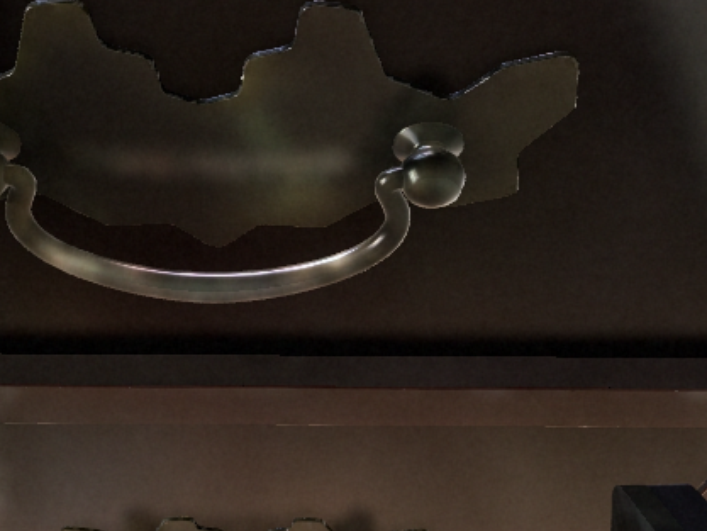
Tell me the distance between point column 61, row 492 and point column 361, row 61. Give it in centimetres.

roughly 15.9 centimetres

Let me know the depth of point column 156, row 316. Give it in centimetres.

Approximately 18.5 centimetres.

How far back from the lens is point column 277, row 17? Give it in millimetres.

Roughly 123 millimetres.

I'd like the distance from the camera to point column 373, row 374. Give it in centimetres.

I'd say 19.9 centimetres.

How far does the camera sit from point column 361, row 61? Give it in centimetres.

Roughly 12.9 centimetres from the viewpoint.

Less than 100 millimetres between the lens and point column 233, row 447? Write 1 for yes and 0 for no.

0

